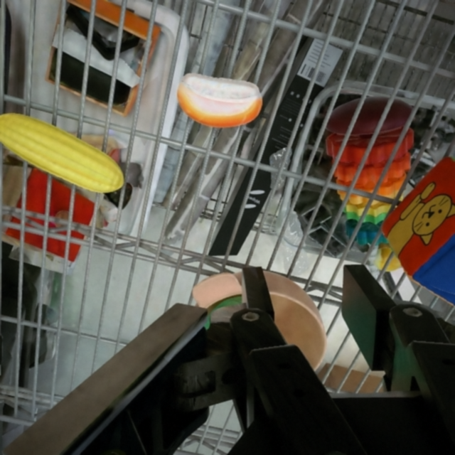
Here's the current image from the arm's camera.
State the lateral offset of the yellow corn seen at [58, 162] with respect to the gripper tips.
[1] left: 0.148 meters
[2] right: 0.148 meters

1

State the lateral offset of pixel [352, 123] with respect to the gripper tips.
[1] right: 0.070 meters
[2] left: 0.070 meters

1

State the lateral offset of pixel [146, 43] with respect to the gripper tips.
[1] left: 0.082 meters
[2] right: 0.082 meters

1

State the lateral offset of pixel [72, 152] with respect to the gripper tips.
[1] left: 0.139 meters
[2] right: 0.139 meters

1

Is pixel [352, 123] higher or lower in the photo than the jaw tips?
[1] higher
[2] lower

1

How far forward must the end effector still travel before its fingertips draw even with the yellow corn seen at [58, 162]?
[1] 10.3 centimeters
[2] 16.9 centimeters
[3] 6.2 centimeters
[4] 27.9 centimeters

2

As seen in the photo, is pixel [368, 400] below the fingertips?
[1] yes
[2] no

1

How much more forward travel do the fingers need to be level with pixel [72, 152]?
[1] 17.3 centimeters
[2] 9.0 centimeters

1

